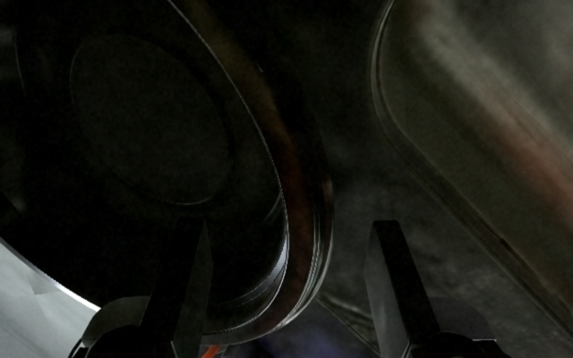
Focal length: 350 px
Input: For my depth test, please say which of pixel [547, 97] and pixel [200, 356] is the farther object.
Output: pixel [200, 356]
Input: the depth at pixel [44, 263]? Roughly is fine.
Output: 18cm
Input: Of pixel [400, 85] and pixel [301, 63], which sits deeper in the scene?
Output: pixel [400, 85]
